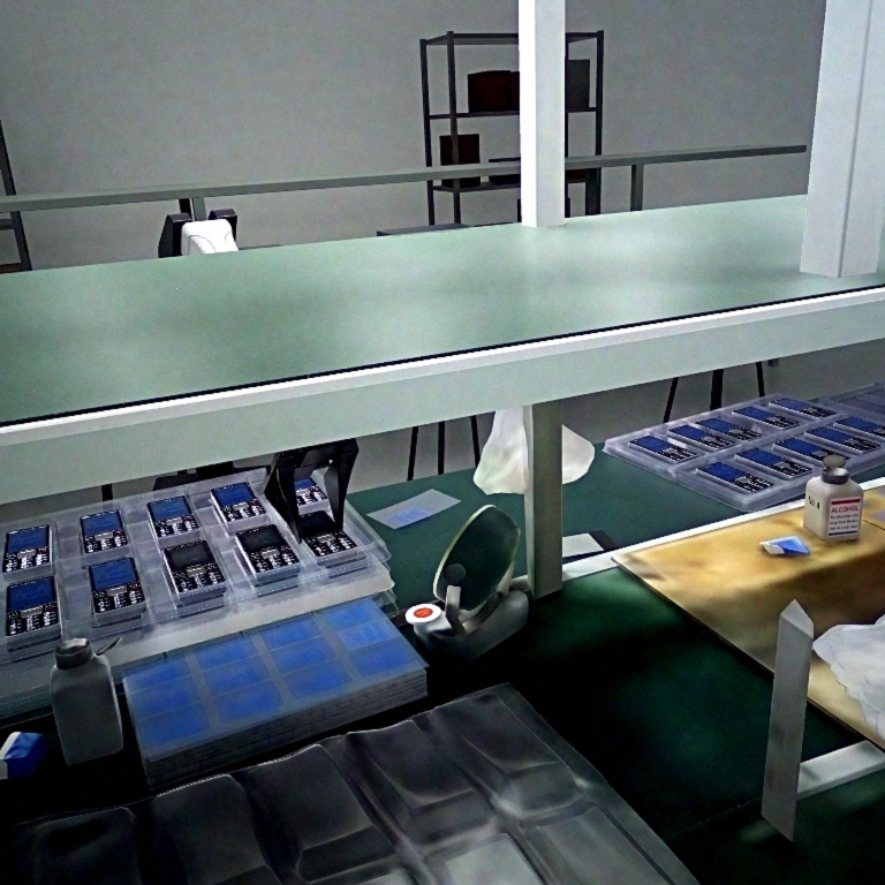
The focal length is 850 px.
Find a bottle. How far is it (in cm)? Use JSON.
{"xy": [100, 716], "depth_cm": 79.6}
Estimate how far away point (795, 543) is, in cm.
110.8
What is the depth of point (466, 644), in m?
0.91
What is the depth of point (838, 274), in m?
0.55
